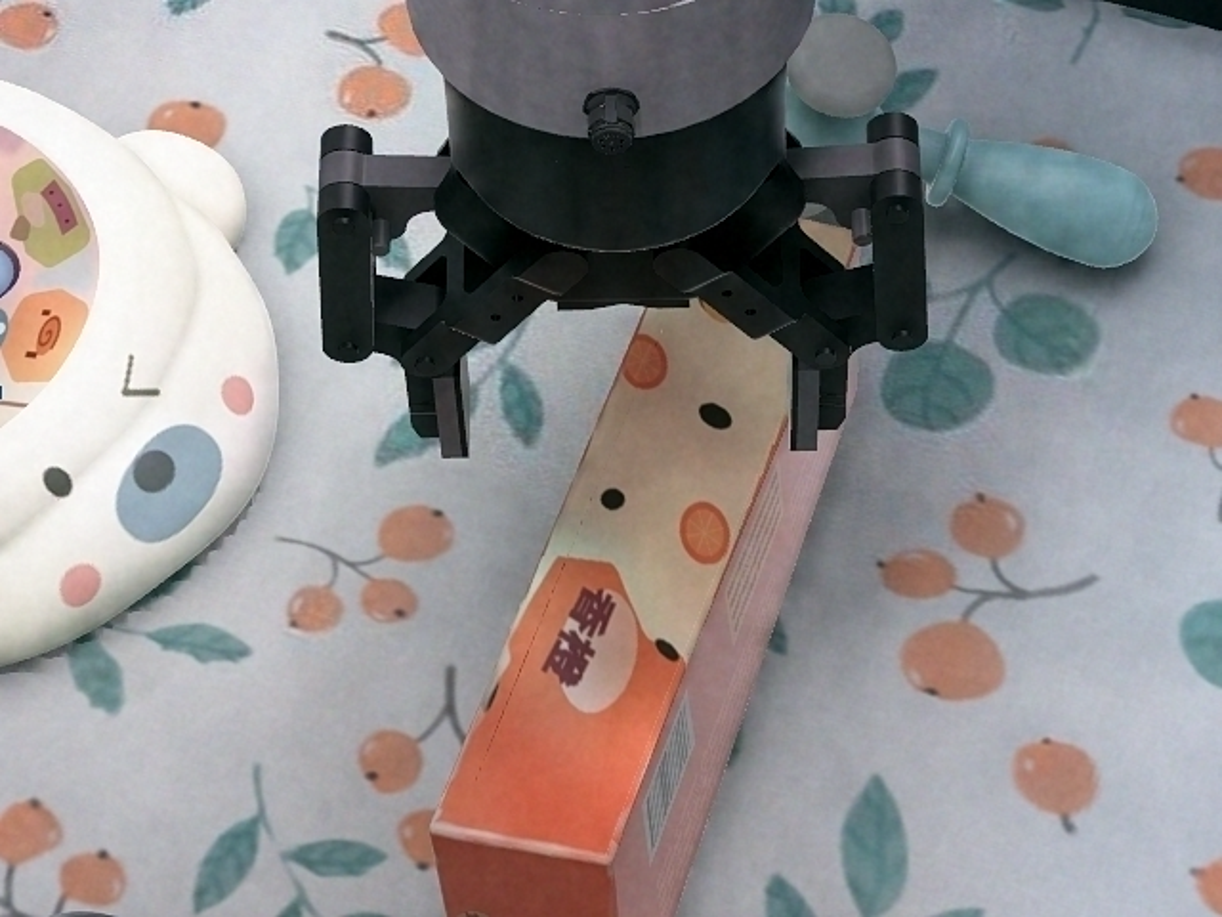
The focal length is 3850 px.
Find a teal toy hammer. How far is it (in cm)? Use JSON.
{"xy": [1114, 230], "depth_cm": 116.2}
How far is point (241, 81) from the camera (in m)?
1.24
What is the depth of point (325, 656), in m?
1.11
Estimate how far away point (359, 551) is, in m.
1.13
